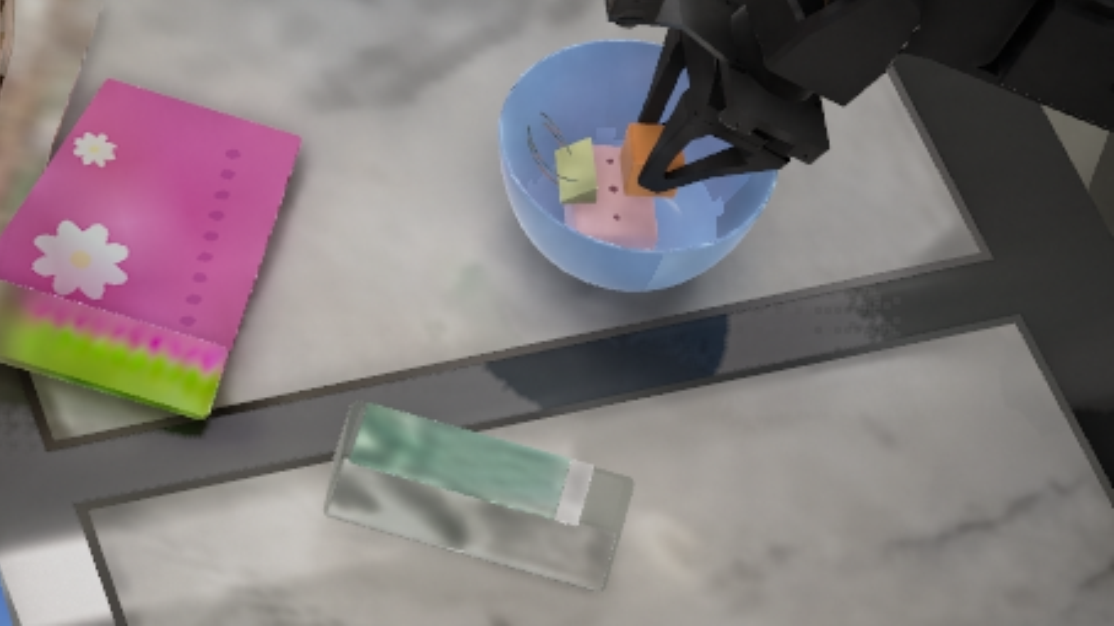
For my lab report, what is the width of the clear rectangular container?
0.2 feet

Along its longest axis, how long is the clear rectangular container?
0.5 feet

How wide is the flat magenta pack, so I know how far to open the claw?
0.4 feet

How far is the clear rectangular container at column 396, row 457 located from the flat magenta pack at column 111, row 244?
0.7 feet

